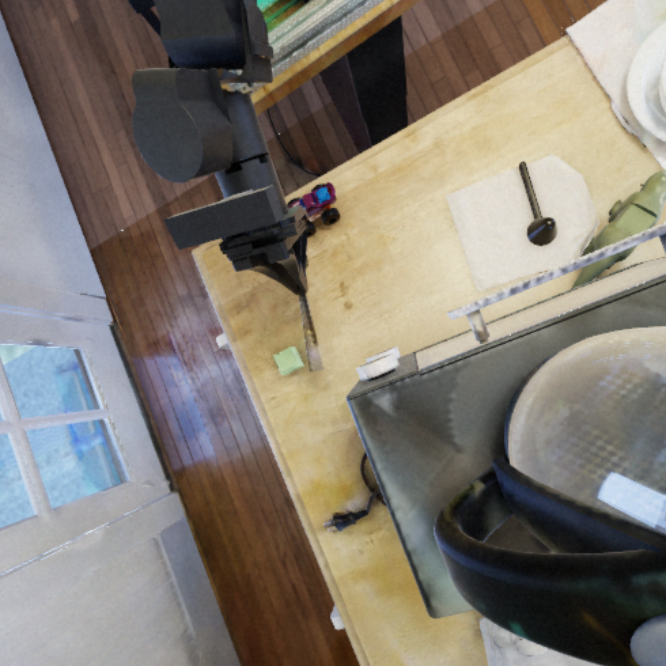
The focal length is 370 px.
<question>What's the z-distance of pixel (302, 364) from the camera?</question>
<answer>54.6 centimetres</answer>
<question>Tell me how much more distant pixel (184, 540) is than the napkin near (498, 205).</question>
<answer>100.6 centimetres</answer>
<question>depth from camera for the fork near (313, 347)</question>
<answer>47.5 centimetres</answer>
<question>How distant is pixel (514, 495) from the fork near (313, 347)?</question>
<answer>31.0 centimetres</answer>
